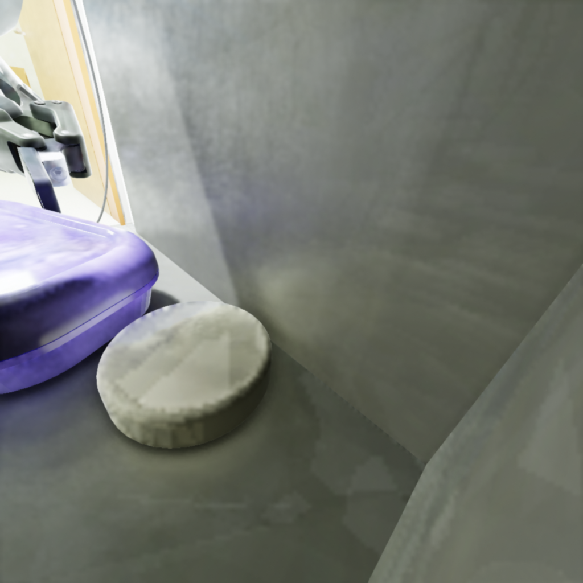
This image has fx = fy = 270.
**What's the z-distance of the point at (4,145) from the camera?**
0.152 m

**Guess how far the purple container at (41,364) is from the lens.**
0.073 m

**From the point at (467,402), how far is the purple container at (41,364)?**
0.107 m

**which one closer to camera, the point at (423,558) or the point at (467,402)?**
the point at (423,558)

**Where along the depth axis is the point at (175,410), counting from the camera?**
0.062 m

